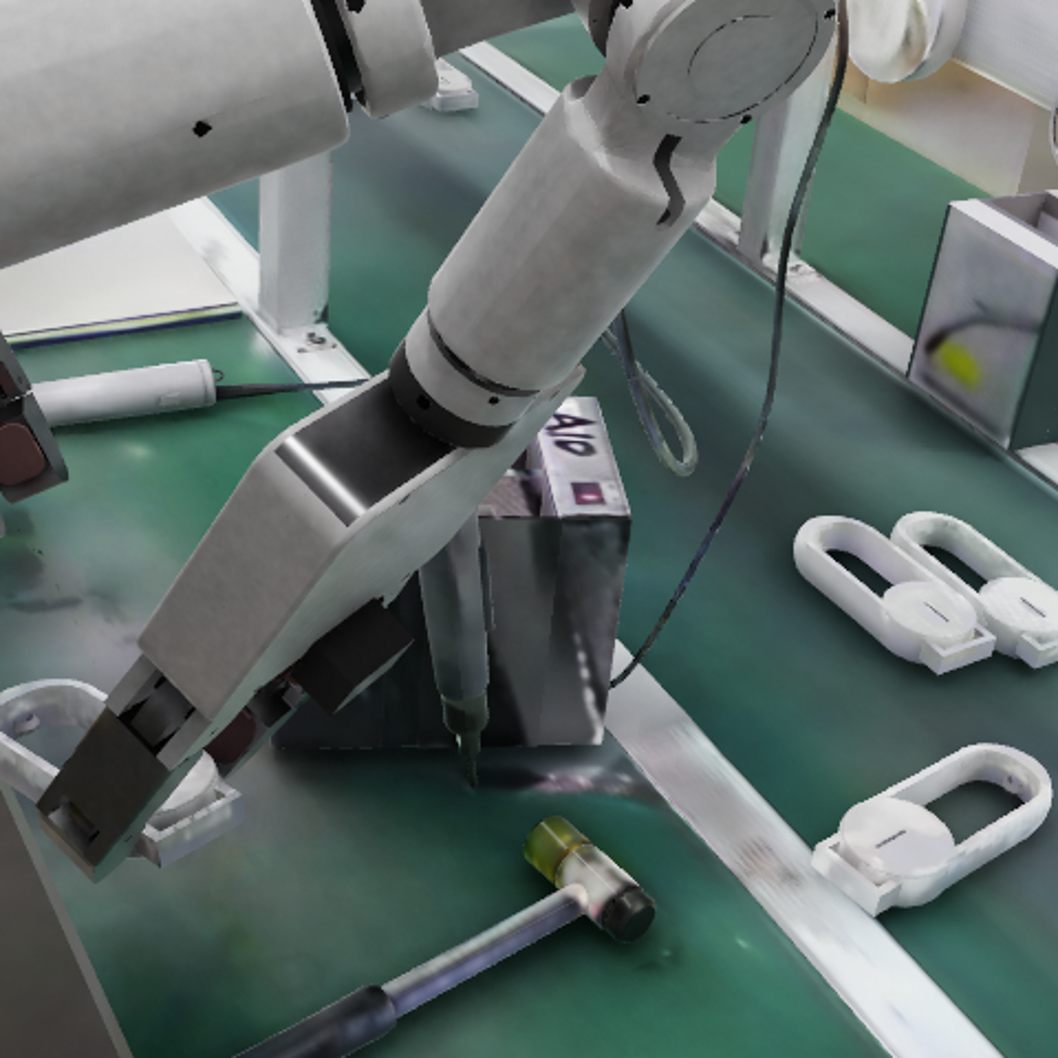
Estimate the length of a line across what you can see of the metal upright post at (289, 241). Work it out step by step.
Physical span ~ 5.4 cm
Edges: (260, 241), (330, 243)
Span in pixels = sqrt((330 - 260)**2 + (243 - 241)**2) = 70 px
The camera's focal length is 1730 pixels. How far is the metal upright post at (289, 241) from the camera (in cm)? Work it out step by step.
Depth = focal length * physical span / span in pixels = 1730 * 5.4 / 70 = 133.5 cm
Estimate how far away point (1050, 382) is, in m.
1.286
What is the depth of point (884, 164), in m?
1.807
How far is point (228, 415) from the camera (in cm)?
123.6
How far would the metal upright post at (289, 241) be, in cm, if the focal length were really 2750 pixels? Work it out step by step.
Depth = focal length * physical span / span in pixels = 2750 * 5.4 / 70 = 212.1 cm
